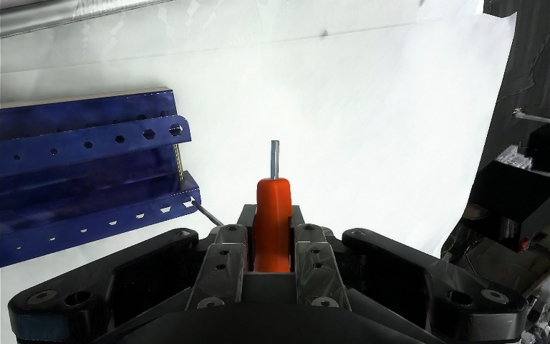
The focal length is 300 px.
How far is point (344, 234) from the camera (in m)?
0.117
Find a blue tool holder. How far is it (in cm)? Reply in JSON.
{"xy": [61, 158], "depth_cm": 22.0}
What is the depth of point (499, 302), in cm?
7.5
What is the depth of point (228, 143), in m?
0.366
